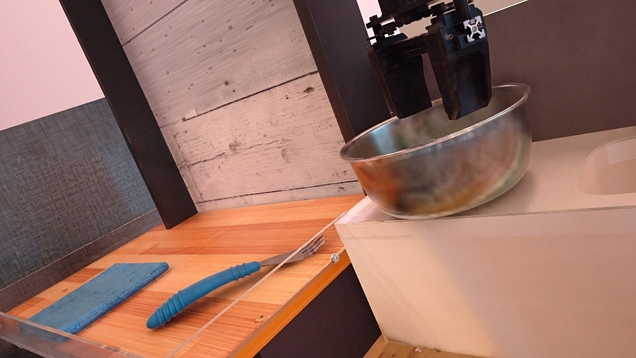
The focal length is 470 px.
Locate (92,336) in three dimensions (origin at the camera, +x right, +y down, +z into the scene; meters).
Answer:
(-0.171, 0.119, 0.360)

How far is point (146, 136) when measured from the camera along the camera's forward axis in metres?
0.599

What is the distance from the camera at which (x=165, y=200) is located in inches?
23.98

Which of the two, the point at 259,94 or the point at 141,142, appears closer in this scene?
the point at 259,94

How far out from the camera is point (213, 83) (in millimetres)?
510

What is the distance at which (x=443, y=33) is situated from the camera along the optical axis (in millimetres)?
231

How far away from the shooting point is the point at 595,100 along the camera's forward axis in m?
0.303

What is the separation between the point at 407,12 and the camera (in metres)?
0.261

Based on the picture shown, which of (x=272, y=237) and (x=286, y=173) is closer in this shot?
(x=272, y=237)

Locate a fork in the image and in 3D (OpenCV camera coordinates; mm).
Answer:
(200,292), at (-81, 78, 326)

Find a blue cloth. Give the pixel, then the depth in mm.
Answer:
(84, 298), 434 mm

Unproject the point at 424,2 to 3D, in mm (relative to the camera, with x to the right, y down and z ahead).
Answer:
(54, -89, 240)

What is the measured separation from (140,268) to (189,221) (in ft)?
0.507

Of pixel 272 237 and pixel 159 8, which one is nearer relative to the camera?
pixel 272 237

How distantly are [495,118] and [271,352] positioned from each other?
18.5cm

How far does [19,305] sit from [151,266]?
0.203 meters

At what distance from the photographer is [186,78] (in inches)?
21.14

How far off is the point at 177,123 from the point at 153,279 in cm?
22.2

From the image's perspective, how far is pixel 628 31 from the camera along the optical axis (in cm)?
27.7
